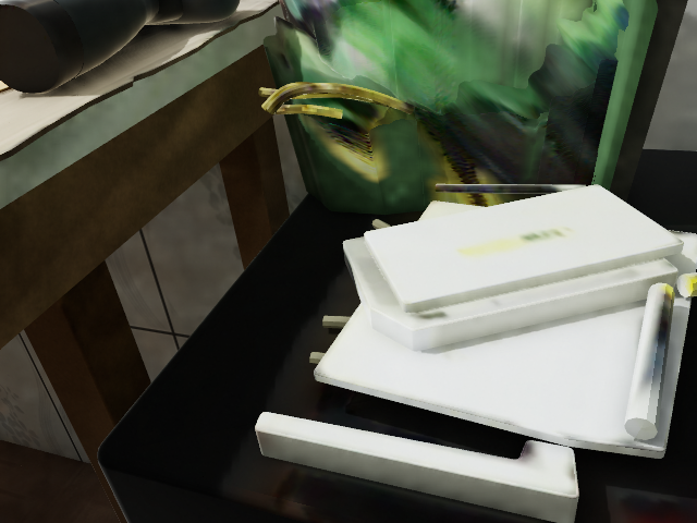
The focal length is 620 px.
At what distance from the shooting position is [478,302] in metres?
0.308

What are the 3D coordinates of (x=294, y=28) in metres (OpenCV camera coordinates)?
(-0.040, -0.172, 0.454)

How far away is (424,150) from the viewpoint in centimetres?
44.1

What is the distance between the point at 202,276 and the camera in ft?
2.618

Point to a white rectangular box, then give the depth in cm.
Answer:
(521,245), 33.6 cm

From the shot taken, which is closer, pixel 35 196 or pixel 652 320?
pixel 652 320

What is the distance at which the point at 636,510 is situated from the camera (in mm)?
248

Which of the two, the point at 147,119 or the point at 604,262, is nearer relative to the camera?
the point at 604,262

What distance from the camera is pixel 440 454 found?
0.257m

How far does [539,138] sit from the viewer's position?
1.348 feet

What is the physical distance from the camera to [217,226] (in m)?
0.742

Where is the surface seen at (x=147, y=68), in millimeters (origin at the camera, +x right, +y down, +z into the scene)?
(-116, -111, 354)

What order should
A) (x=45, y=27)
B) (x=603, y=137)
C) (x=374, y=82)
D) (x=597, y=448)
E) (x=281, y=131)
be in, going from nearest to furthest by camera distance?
(x=597, y=448) → (x=45, y=27) → (x=603, y=137) → (x=374, y=82) → (x=281, y=131)

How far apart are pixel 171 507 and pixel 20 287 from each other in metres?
0.137

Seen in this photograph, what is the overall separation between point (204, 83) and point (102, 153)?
0.119 meters

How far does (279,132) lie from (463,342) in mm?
402

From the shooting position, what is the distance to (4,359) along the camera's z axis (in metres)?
1.077

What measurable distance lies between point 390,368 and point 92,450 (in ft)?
0.945
